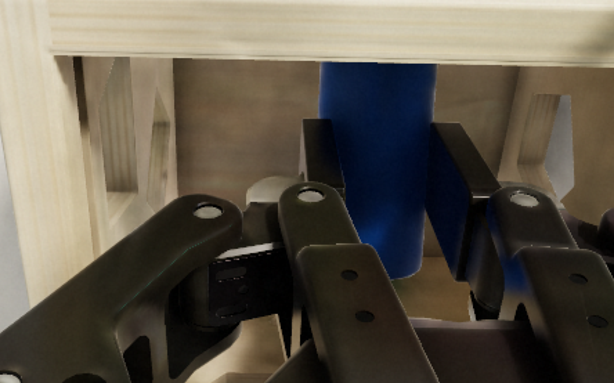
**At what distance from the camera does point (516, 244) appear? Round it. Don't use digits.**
Eleven centimetres

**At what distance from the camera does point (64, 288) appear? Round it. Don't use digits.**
Ten centimetres

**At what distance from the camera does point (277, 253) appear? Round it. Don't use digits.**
Twelve centimetres

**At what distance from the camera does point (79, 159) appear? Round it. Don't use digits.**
Eleven centimetres

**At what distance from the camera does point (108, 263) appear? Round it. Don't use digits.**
Ten centimetres

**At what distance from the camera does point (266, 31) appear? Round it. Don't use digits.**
Nine centimetres

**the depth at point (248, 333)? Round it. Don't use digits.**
Twenty-three centimetres

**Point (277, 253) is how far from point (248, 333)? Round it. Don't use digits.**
Twelve centimetres

